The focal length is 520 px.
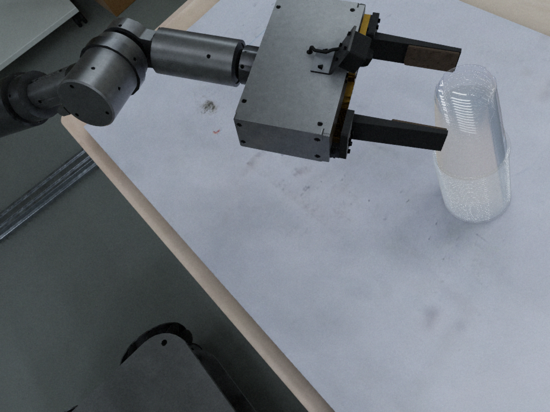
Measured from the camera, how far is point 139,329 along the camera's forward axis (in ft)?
4.60

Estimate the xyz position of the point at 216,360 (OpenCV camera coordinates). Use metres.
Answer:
(-0.127, 0.334, 1.116)

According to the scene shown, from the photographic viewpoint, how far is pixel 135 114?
84.3 centimetres

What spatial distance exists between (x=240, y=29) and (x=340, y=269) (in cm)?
46.9

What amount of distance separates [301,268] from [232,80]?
9.51 inches

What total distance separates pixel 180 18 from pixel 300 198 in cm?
49.7

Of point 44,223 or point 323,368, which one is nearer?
point 323,368

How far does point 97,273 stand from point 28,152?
0.69 metres

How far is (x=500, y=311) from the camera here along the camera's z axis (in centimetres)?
51.1

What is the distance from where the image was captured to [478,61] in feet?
2.17

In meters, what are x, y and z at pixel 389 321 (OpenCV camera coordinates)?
(0.120, 0.121, 0.544)

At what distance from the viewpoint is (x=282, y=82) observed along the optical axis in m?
0.45

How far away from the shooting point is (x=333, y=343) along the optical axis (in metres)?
0.55

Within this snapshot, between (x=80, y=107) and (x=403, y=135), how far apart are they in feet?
0.93

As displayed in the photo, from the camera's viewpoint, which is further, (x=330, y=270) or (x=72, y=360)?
(x=72, y=360)

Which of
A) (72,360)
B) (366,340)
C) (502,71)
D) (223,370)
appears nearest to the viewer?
(366,340)

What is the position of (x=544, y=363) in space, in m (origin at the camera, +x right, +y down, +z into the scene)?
(0.249, 0.146, 0.477)

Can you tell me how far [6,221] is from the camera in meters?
1.74

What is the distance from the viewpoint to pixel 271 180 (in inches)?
26.96

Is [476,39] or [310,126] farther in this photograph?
[476,39]

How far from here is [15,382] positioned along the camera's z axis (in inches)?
57.50

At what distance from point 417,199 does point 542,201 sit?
13.0 centimetres

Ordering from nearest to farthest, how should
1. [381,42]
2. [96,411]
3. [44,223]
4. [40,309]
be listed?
[381,42], [96,411], [40,309], [44,223]
